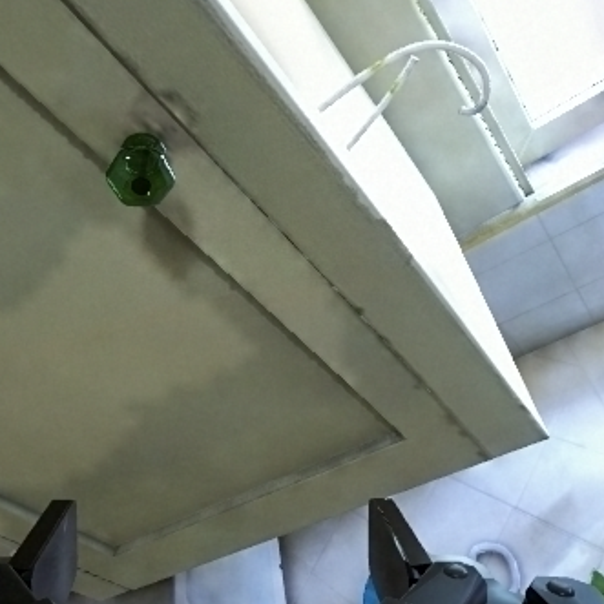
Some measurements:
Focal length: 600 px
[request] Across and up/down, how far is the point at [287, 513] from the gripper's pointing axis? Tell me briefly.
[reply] It's 0.049 metres right and 0.155 metres down.
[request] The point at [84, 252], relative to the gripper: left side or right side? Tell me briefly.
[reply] Looks like left.
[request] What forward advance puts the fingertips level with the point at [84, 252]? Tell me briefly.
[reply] About 0.163 metres along the axis.
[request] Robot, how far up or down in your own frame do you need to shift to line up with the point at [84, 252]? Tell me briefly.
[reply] 0.076 metres up in the wrist view.
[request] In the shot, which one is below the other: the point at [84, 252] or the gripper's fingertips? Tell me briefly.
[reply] The gripper's fingertips appear below the point at [84, 252] in the shot.
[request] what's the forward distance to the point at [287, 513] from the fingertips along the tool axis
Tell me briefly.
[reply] Looks like 0.347 metres.
